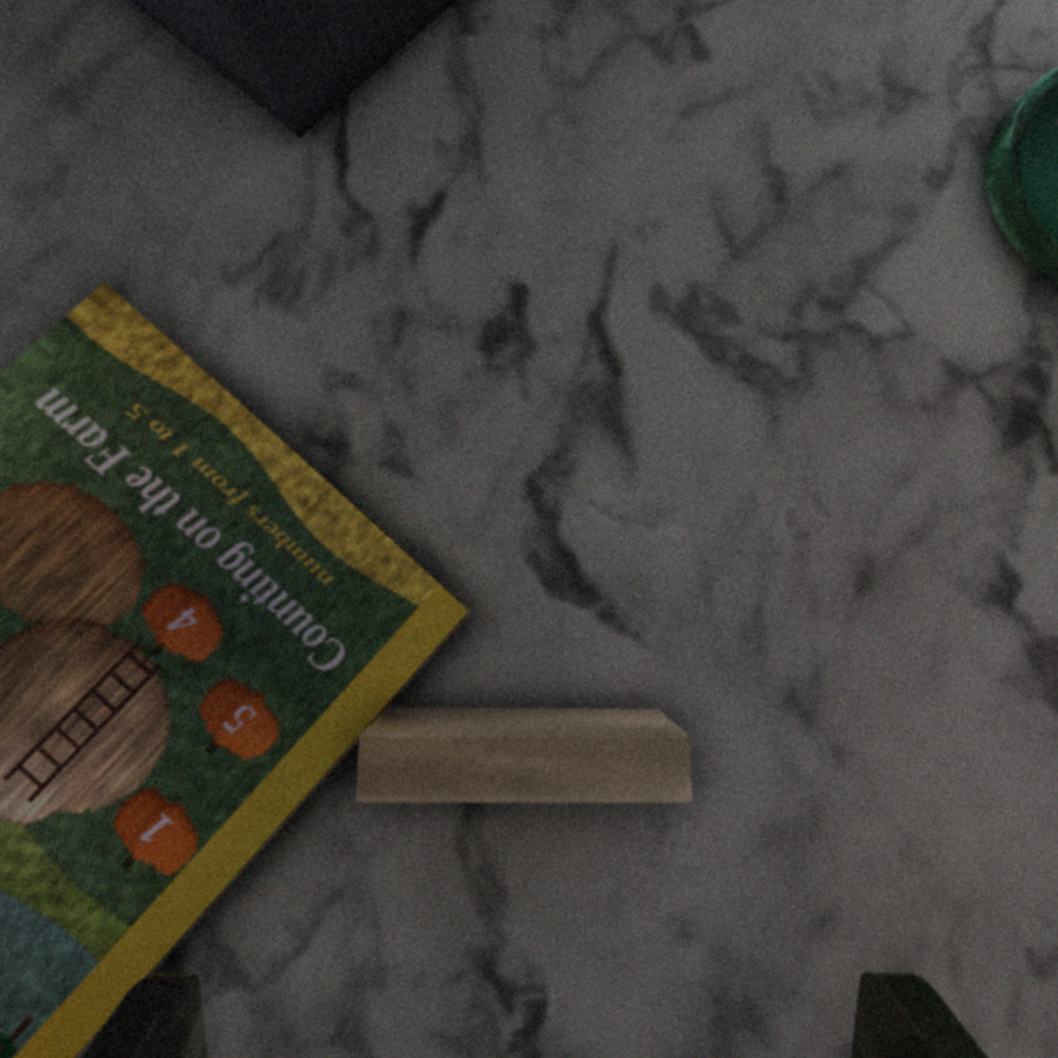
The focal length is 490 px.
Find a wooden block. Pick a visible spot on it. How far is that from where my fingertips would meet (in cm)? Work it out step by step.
Where the fingertips would meet: at (531, 931), depth ~ 7.8 cm
Wooden block: at (521, 746), depth ~ 11.1 cm
Ahead = object depth - fingertip depth = 11.1 - 7.8 = 3.3 cm
Right of the fingertips ~ -0.1 cm
Down from the fingertips ~ -1.4 cm
Straight-line distance = sqrt(ahead**2 + right**2 + down**2) = sqrt(3.3**2 + (-0.1)**2 + (-1.4)**2) = 3.6 cm
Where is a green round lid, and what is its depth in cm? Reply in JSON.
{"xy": [1054, 185], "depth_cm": 15.7}
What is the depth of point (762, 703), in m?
0.14
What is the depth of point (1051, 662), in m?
0.14
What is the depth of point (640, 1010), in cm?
12.6
